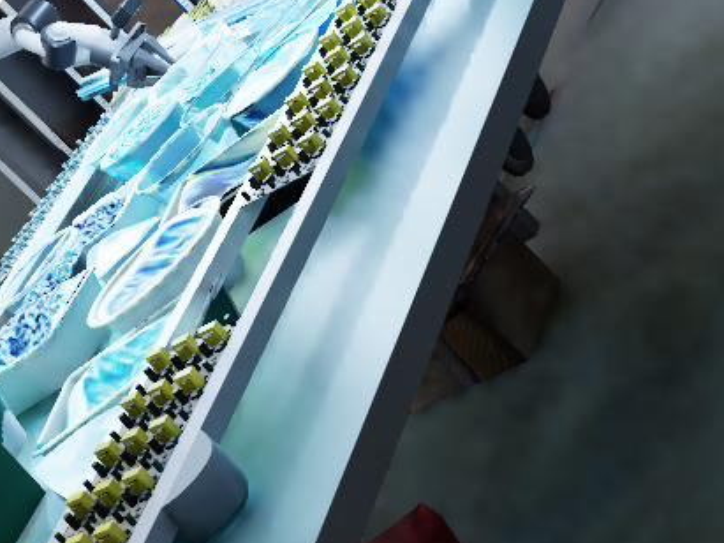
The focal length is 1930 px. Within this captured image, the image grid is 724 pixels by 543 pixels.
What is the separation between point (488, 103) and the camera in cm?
193.0

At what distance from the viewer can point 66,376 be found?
2311mm

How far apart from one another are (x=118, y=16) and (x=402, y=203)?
111.8cm

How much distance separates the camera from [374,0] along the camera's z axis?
2288 millimetres

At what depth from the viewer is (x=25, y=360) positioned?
230.2cm

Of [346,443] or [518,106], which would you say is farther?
[518,106]

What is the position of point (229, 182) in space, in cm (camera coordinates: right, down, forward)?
(-15.7, -10.6, 230.4)

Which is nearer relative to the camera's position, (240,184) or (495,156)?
(495,156)

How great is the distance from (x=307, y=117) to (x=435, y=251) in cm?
39.1

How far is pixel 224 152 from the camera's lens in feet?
7.644

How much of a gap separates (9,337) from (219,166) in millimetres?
340

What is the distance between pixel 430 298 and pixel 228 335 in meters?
0.198

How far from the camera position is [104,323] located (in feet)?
6.814

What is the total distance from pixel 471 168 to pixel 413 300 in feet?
0.698

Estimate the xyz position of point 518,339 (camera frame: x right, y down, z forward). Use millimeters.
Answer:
(259, 113, 3256)

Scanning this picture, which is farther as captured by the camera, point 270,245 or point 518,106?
point 270,245

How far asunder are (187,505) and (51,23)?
154.8cm

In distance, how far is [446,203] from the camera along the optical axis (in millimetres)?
1799

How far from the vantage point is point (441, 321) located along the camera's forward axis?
169.4 cm

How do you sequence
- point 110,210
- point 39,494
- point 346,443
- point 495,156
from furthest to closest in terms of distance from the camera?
point 110,210, point 39,494, point 495,156, point 346,443

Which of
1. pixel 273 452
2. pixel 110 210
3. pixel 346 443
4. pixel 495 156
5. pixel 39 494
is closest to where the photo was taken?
pixel 346 443

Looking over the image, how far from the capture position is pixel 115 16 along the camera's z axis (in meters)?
2.891

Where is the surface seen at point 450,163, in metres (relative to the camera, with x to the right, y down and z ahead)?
(0.084, -0.104, 1.879)
